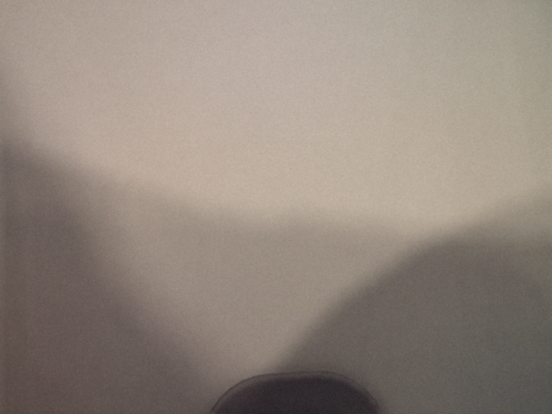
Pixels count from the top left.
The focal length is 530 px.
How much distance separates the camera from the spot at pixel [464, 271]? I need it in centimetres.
I'd say 4.7 centimetres.
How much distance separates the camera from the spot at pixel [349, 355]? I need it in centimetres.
I'd say 4.6 centimetres.
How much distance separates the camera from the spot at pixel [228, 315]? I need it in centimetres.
I'd say 4.6 centimetres.
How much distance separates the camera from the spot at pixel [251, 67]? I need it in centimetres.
I'd say 4.9 centimetres.
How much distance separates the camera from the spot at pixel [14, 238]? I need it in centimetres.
I'd say 4.7 centimetres.
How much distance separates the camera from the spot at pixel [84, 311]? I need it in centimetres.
I'd say 4.6 centimetres.
